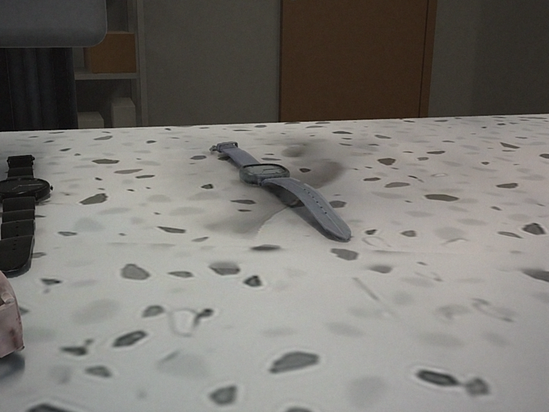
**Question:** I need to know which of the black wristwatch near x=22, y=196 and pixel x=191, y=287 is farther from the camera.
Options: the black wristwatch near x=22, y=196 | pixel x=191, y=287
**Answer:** the black wristwatch near x=22, y=196

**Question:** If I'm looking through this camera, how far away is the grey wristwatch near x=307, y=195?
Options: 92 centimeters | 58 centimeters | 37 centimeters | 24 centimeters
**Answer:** 37 centimeters

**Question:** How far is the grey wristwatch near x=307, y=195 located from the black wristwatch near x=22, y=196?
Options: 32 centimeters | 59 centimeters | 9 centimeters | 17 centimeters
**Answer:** 17 centimeters

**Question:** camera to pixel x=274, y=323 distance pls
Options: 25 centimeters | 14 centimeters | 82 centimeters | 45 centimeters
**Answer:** 25 centimeters

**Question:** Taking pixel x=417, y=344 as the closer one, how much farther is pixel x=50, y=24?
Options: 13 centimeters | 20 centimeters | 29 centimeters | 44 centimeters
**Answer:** 44 centimeters

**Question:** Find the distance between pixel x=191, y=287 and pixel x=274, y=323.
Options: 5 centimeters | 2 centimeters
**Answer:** 5 centimeters

